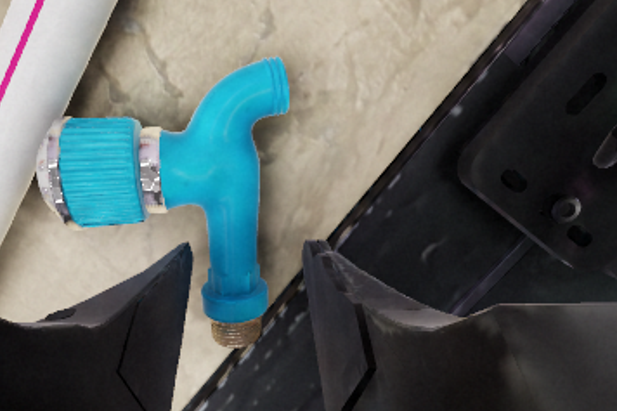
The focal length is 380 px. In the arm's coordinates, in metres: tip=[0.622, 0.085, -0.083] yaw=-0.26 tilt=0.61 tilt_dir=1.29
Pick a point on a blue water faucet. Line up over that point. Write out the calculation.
Blue water faucet: pixel (196, 165)
Going straight down, the gripper lands at: (254, 230)
Gap right in the image: about -0.018 m
Gap up in the image: about 0.029 m
Image right, in the arm's axes = (cos(yaw), sin(yaw)) = (cos(-0.26), sin(-0.26)) = (0.966, -0.257)
Image up, in the arm's axes = (-sin(yaw), cos(yaw)) = (0.257, 0.966)
Move = gap right * image right + gap up * image up = -0.018 * (0.966, -0.257) + 0.029 * (0.257, 0.966) = (-0.010, 0.033) m
Goal = tip + move = (0.622, 0.085) + (-0.010, 0.033) = (0.612, 0.118) m
Length of the move = sqrt((-0.010)^2 + 0.033^2) = 0.034 m
Lined up already (within 0.02 m)? 0.034 >= 0.02, so no
